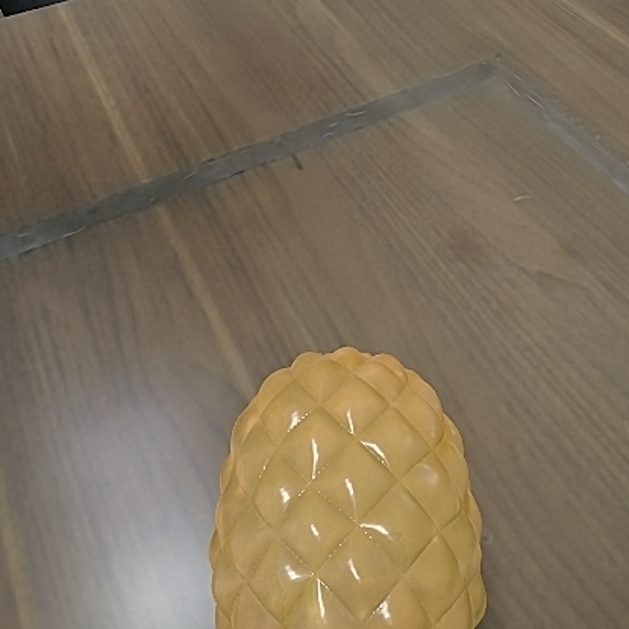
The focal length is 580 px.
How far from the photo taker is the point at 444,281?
0.965 ft

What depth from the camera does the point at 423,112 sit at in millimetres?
356

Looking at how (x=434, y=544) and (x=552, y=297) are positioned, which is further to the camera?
(x=552, y=297)

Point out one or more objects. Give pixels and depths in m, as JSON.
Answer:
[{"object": "yellow-orange pineapple-shaped decoration", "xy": [381, 487], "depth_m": 0.163}]

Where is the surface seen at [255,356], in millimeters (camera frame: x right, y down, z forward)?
(-27, 18, 273)

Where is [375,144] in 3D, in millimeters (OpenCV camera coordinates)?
(37, -103, 341)

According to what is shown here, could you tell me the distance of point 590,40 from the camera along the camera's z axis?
39.5 cm

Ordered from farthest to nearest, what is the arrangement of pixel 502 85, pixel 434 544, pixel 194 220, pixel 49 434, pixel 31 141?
1. pixel 502 85
2. pixel 31 141
3. pixel 194 220
4. pixel 49 434
5. pixel 434 544

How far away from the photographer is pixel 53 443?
252 mm

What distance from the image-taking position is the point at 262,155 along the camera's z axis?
33.6cm

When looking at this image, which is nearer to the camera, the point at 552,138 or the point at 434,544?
the point at 434,544

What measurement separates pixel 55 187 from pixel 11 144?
0.050 m

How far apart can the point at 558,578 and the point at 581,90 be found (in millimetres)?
292

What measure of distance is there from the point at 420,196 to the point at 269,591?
0.226 m

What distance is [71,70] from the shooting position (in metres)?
0.374

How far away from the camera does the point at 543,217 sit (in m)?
0.315

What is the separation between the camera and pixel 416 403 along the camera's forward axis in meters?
0.183

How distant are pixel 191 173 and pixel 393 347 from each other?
15.5cm
